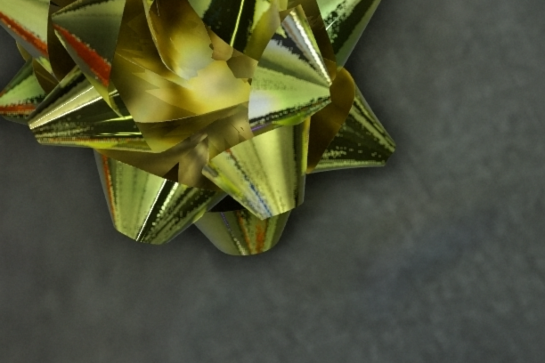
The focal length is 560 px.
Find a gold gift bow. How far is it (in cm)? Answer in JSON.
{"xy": [259, 54], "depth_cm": 8.4}
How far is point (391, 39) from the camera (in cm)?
10.9
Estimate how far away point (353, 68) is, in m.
0.110
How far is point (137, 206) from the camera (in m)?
0.090
